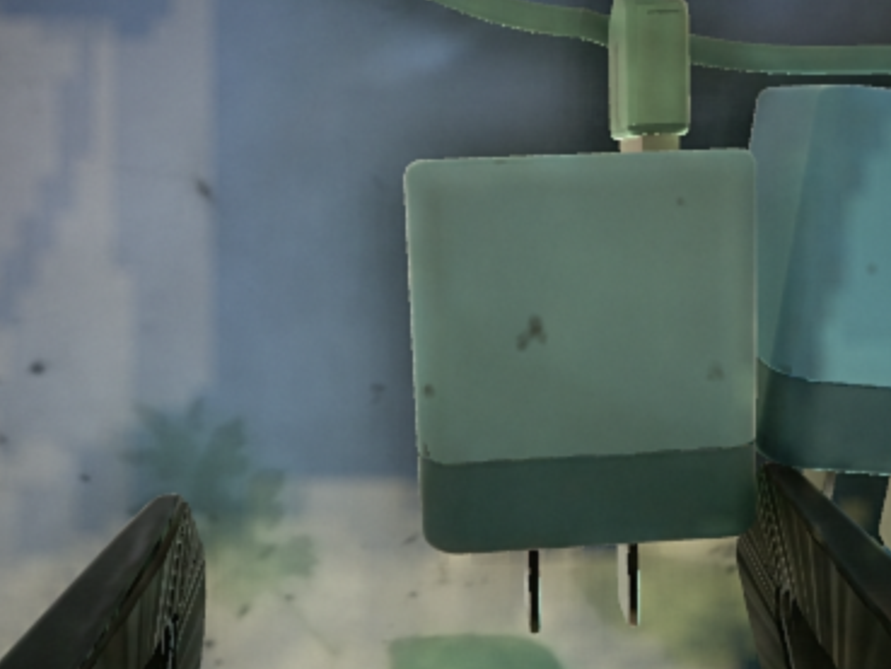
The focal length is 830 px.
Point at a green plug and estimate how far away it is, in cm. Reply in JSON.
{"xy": [590, 380], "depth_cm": 9.2}
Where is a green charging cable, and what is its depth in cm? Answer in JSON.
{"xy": [515, 10], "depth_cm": 10.6}
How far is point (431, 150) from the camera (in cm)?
11.3
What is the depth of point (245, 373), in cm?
11.8
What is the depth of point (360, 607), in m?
0.126
